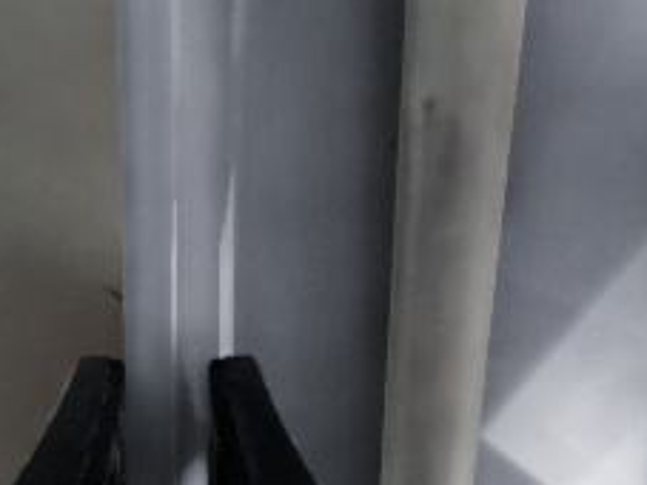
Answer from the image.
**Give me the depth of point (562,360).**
~15.2cm.

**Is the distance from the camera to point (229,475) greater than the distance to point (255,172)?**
No.

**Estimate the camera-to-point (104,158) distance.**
~22.7cm.

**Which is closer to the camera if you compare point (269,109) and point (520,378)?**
Point (269,109).

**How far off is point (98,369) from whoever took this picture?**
~10.8cm.

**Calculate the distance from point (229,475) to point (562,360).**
~8.2cm.

